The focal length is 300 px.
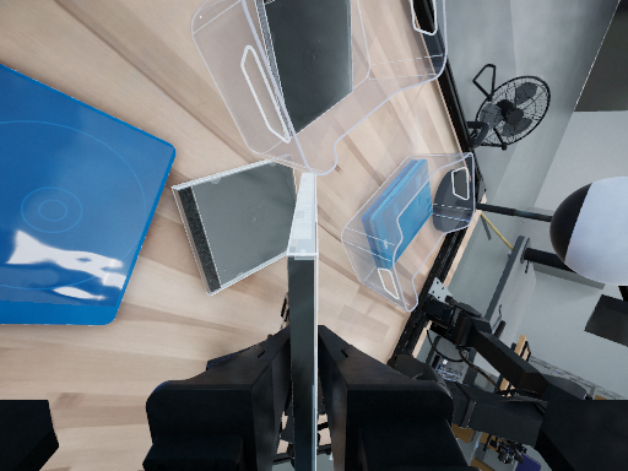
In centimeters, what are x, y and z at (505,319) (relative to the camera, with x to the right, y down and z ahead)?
(78.0, 34.1, 121.7)

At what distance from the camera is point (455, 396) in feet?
1.222

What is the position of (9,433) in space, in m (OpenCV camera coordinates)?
(-0.067, 0.043, 0.066)

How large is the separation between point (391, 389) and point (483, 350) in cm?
64.4

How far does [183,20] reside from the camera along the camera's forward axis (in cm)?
25.7

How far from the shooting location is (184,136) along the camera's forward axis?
281 millimetres

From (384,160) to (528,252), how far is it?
2.907 feet

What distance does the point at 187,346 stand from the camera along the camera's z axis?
34.1 centimetres

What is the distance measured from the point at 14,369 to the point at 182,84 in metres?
0.272

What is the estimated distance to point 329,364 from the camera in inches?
4.26

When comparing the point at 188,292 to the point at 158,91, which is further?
the point at 188,292

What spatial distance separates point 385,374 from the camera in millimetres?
87

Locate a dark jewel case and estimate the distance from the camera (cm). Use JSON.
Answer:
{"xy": [307, 324], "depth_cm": 10.9}

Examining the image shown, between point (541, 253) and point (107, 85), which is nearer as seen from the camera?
point (107, 85)

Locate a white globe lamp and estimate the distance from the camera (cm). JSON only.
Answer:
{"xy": [588, 232], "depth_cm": 49.9}

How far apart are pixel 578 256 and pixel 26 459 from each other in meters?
0.695

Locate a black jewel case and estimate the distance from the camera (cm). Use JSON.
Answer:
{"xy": [259, 223], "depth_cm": 35.4}

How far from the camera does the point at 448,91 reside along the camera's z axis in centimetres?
58.0

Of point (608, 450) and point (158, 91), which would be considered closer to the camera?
point (608, 450)

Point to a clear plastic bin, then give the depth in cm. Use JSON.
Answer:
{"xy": [380, 226], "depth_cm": 44.5}

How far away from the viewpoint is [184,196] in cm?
28.6
